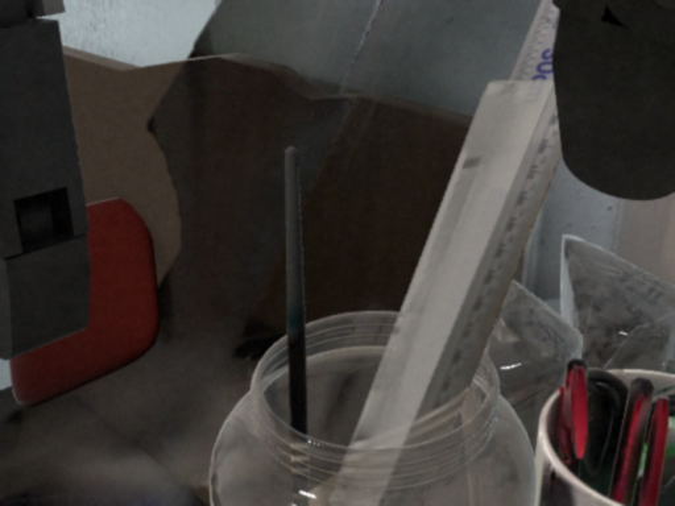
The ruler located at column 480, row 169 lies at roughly 12.2 inches from the camera.
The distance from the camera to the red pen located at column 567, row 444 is 12.3 inches.
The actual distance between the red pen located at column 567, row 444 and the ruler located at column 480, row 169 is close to 4.1 inches.
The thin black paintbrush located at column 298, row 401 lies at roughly 12.0 inches from the camera.
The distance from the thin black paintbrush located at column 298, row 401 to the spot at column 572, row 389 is 3.8 inches.
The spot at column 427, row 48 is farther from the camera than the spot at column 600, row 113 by 14.6 inches.
